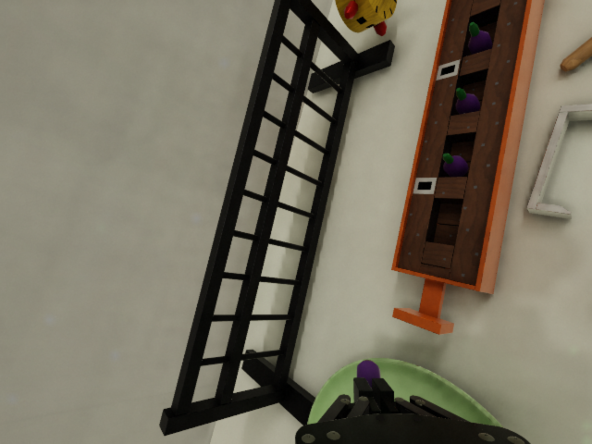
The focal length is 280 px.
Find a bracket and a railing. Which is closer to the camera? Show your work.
Bracket: pixel (541, 188), depth ≈ 19.3 cm
Railing: pixel (263, 376), depth ≈ 34.8 cm
Comparison: 19.3 < 34.8
Closer to the camera: bracket
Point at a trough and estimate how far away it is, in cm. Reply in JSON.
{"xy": [436, 212], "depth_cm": 22.9}
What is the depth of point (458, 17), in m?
0.243
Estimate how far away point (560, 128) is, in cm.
19.3
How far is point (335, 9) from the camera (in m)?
0.433
